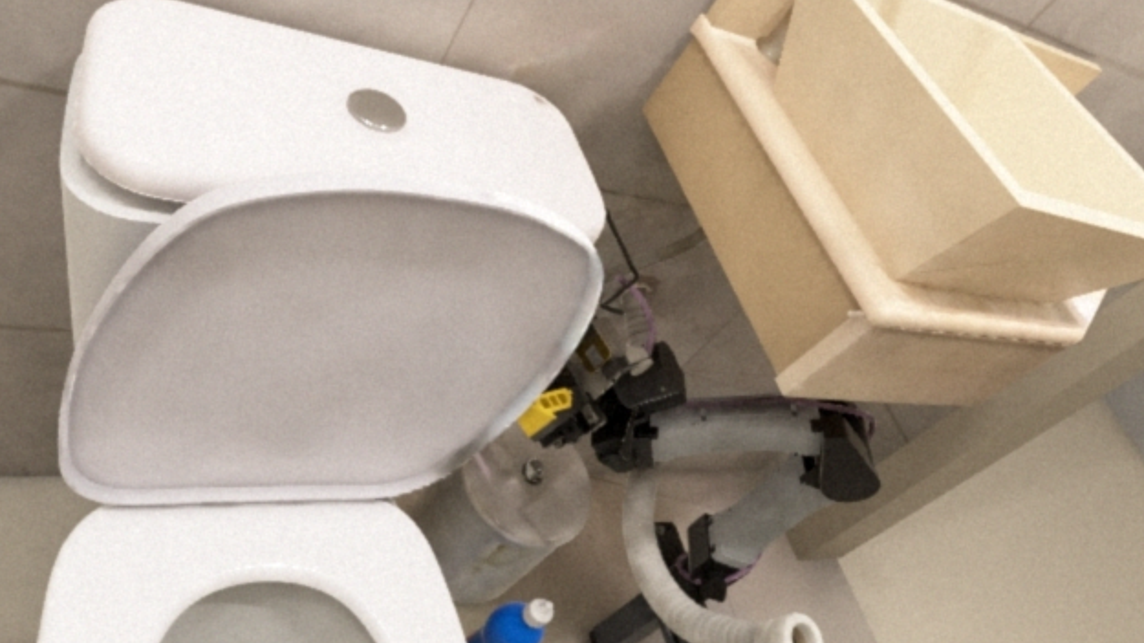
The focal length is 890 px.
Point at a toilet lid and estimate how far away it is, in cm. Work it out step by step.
Location: (218, 337)
Edges: (79, 342), (585, 328)
Size in the image = √((585 - 79)² + (342 - 328)²) = 506 px
True size ≈ 38.2 cm
Depth = focal length · true size / size in the image = 890 · 38.2 / 506 = 67.2 cm
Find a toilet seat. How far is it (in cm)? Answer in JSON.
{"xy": [92, 609], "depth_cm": 71.8}
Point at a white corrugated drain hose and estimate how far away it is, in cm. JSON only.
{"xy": [771, 642], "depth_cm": 79.5}
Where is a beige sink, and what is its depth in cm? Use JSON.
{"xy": [846, 119], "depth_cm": 69.3}
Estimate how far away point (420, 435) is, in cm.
82.7
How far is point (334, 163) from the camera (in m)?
0.615
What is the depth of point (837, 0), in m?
0.690
